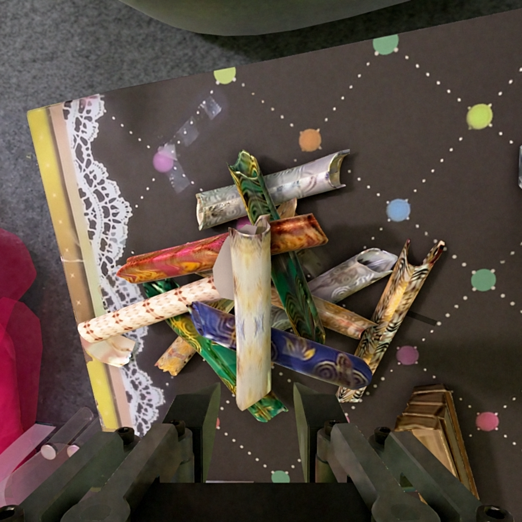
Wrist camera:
How far across, left or right, is the purple roll at (319, 360) from the jaws? Answer in a sentence. -> That's 0.03m right.
How far does the hand need to go straight ahead to be even with the gold roll at (392, 311)? Tell me briefly. -> Around 0.08m forward.
Using the camera on the wrist, should the hand be nudged up or down to point right at the cream roll at (246, 278)? Tell me briefly. -> Needs to go up.
Estimate depth: the cream roll at (246, 278). Answer in a sentence. -> Its depth is about 0.21m.
